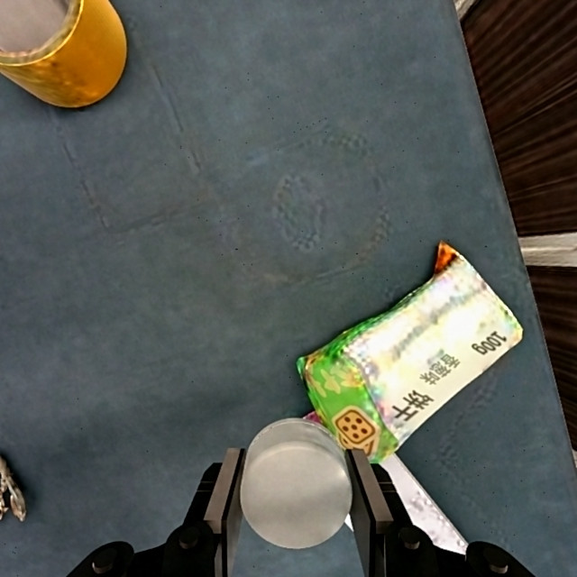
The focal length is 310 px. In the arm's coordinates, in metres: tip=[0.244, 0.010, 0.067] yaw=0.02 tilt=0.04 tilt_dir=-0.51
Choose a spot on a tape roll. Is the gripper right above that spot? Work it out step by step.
Tape roll: pixel (82, 50)
Where the gripper would land: (285, 356)
Gap right in the picture ≈ -0.132 m
Gap up in the picture ≈ 0.216 m
Picture right, in the arm's axes = (cos(yaw), sin(yaw)) = (cos(0.02), sin(0.02)) = (1.000, 0.020)
Picture up, in the arm's axes = (-sin(yaw), cos(yaw)) = (-0.020, 1.000)
Move = gap right × picture right + gap up × picture up = -0.132 × (1.000, 0.020) + 0.216 × (-0.020, 1.000) = (-0.136, 0.213) m
Target = tip + move = (0.244, 0.010) + (-0.136, 0.213) = (0.108, 0.223) m
Distance to move = √((-0.136)² + 0.213²) = 0.253 m
Lined up (within 0.02 m)? 0.253 ≥ 0.02, so no
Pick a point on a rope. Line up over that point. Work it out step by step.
Rope: pixel (22, 507)
Where the gripper would land: (285, 356)
Gap right in the picture ≈ -0.223 m
Gap up in the picture ≈ -0.127 m
Picture right, in the arm's axes = (cos(yaw), sin(yaw)) = (cos(0.02), sin(0.02)) = (1.000, 0.020)
Picture up, in the arm's axes = (-sin(yaw), cos(yaw)) = (-0.020, 1.000)
Move = gap right × picture right + gap up × picture up = -0.223 × (1.000, 0.020) + (-0.127) × (-0.020, 1.000) = (-0.220, -0.131) m
Target = tip + move = (0.244, 0.010) + (-0.220, -0.131) = (0.024, -0.121) m
Distance to move = √((-0.220)² + (-0.131)²) = 0.256 m
Lined up before moving (within 0.02 m)? 0.256 ≥ 0.02, so no
